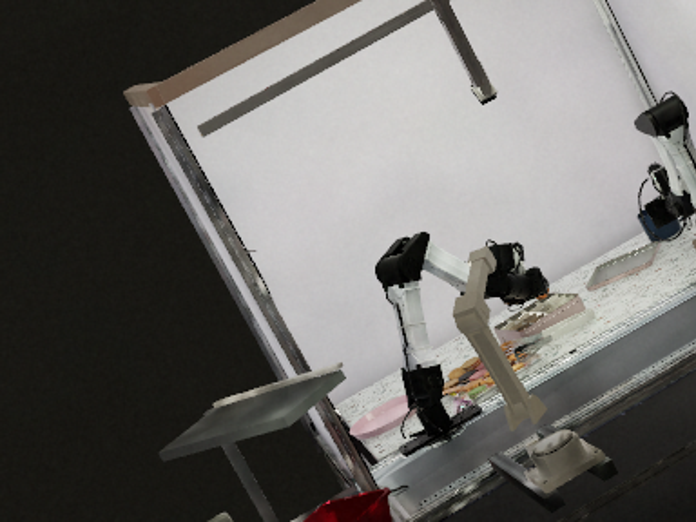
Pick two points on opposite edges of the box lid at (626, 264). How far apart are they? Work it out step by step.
Actual span ≈ 19.5 cm
Endpoints: (587, 281), (657, 252)
Apparent span = √((657 - 587)² + (281 - 252)²) = 76 px
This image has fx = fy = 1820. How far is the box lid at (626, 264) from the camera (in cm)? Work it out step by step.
Depth = focal length × actual span / apparent span = 1820 × 19.5 / 76 = 467.0 cm
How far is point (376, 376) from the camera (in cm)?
483.7
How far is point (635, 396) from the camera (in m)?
3.67
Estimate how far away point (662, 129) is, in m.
4.12
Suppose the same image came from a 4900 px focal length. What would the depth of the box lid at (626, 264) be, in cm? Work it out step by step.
Depth = focal length × actual span / apparent span = 4900 × 19.5 / 76 = 1257.2 cm
